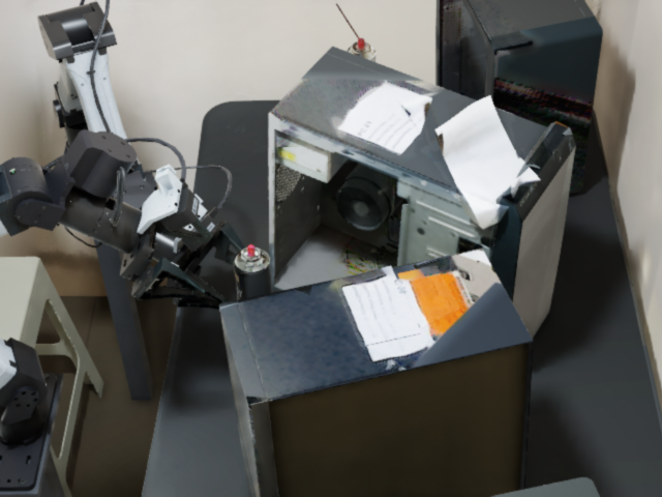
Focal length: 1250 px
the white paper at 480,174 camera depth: 160 centimetres
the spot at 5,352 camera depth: 167 centimetres
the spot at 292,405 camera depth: 138 centimetres
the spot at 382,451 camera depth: 146 centimetres
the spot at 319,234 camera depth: 201 centimetres
